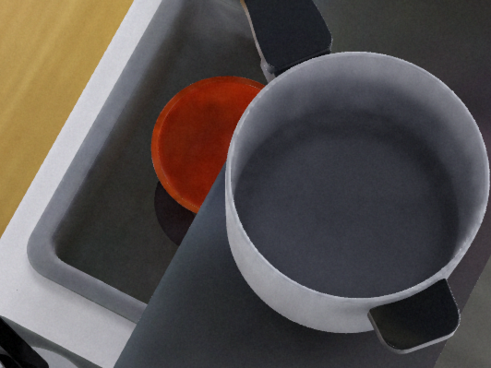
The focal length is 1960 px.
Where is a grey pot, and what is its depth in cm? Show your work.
Pixel: (401, 183)
Edges: (344, 332), (368, 52)
Size in pixels = √((368 − 344)² + (332 − 52)²) = 281 px
Real size ≈ 13.5 cm
Distance = focal length × real size / size in pixels = 1960 × 13.5 / 281 = 94.2 cm
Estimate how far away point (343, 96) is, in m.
0.979
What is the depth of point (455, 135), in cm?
94.6
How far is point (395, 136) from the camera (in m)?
1.001
